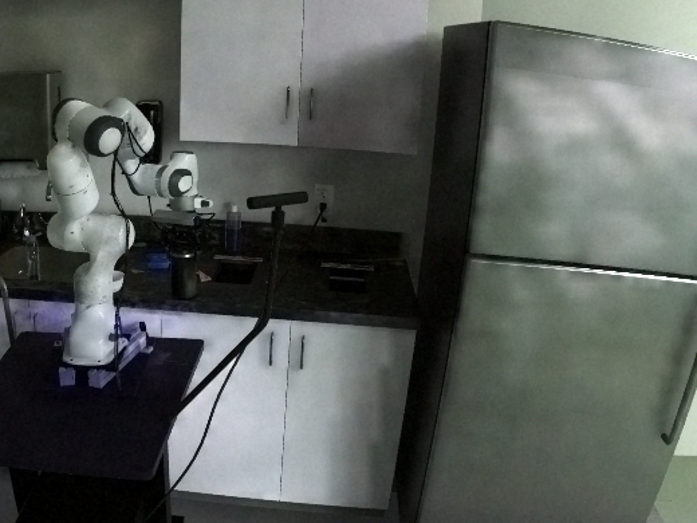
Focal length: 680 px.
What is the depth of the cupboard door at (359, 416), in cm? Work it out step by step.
True size ~ 39.7 cm
Opposite edges: (285, 410), (403, 420)
Size in pixels = sqrt((403 - 285)**2 + (420 - 410)**2) = 118 px
Depth = focal length * true size / size in pixels = 680 * 39.7 / 118 = 228.8 cm
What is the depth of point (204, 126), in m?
2.187
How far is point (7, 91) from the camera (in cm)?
234.7
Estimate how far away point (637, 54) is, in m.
1.410
